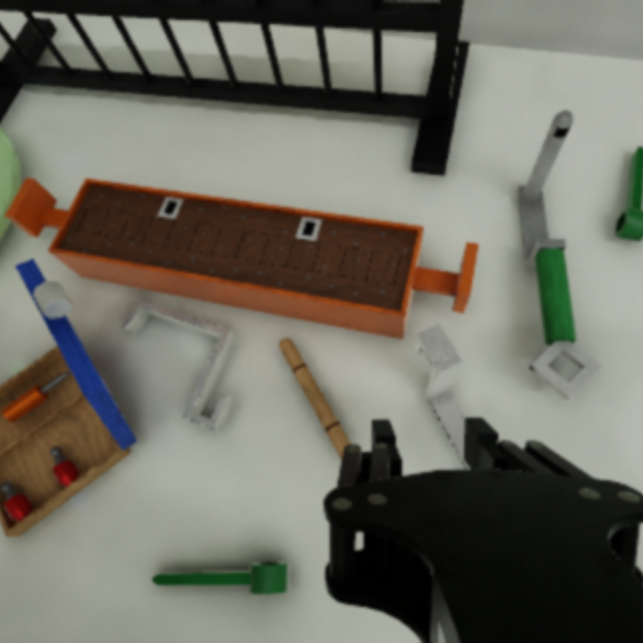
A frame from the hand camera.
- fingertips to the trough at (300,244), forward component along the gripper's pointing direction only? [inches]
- 5.2in
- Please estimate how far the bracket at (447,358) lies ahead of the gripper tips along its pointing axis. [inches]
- 2.0in
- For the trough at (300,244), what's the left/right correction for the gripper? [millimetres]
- 57mm left
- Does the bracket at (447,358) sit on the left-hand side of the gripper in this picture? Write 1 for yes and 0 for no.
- 0
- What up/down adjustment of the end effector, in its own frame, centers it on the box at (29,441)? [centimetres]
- 5.1cm down
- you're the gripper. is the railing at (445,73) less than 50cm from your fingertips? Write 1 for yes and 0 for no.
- 1
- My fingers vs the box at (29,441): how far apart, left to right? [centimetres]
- 24.1cm left
